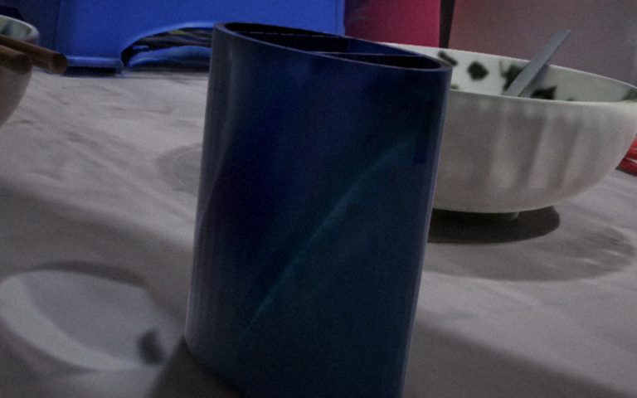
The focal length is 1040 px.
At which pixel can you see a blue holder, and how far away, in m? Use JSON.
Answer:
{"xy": [340, 253], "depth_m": 0.260}

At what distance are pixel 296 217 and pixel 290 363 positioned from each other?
3.9 centimetres

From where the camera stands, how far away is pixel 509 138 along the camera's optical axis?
43.0cm

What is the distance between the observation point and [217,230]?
288mm

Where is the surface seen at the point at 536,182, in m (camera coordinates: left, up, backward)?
(-0.093, 0.007, -0.447)

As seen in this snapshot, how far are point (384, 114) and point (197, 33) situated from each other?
0.74m

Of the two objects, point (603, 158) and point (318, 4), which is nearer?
point (603, 158)

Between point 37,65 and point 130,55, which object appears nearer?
point 37,65

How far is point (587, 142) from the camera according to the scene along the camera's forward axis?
44.5 centimetres

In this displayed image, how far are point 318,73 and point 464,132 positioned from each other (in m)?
0.18

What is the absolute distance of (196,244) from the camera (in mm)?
306

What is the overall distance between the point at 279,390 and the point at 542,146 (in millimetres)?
204

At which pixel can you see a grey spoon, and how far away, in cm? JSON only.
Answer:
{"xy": [553, 42], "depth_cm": 59.1}

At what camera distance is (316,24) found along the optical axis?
91.1 centimetres

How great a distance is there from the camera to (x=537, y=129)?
0.43 meters

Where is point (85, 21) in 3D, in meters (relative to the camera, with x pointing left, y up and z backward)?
(0.177, 0.135, -0.790)

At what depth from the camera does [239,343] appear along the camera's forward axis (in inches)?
11.12

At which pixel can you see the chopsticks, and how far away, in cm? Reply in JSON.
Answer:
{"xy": [17, 64], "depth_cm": 33.5}

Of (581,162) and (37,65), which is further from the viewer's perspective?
(581,162)

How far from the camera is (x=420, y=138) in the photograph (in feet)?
0.83
